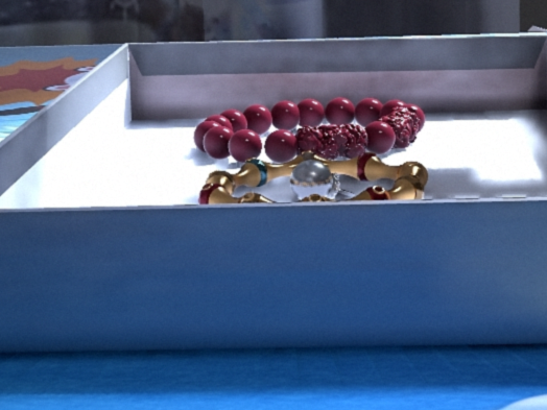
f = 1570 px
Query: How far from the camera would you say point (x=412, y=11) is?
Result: about 123.5 centimeters
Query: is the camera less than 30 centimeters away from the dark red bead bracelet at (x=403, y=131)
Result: no
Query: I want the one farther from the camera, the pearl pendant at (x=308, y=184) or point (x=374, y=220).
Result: the pearl pendant at (x=308, y=184)
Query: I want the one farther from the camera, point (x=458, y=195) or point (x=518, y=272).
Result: point (x=458, y=195)
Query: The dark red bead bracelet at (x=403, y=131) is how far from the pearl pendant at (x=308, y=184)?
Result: about 9.1 centimeters
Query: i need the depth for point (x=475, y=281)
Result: about 35.2 centimeters
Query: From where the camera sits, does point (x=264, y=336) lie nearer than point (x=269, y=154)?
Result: yes
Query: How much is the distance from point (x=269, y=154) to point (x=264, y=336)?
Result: about 19.8 centimeters
